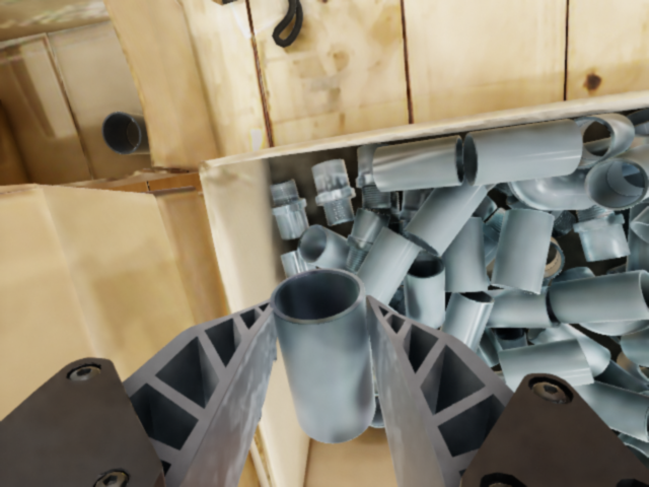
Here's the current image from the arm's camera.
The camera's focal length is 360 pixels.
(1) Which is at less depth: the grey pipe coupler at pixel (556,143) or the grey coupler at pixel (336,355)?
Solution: grey coupler
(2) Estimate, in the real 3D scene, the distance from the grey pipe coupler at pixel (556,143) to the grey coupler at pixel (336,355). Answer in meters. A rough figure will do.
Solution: 0.15
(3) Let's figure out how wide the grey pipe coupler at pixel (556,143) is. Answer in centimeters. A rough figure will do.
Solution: 3
